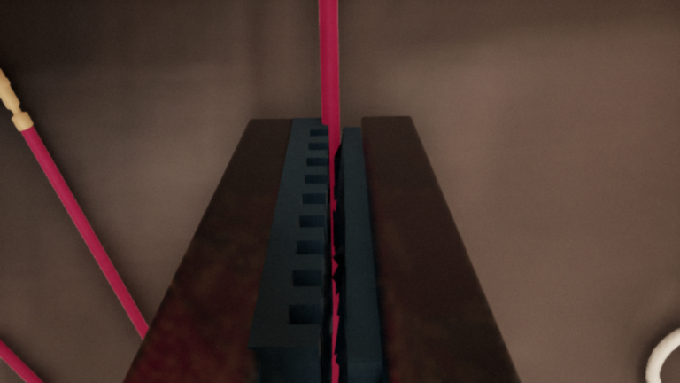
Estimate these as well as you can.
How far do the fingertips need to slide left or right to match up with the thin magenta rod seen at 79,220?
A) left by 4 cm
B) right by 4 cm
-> A
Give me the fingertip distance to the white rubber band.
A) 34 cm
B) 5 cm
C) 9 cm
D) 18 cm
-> C
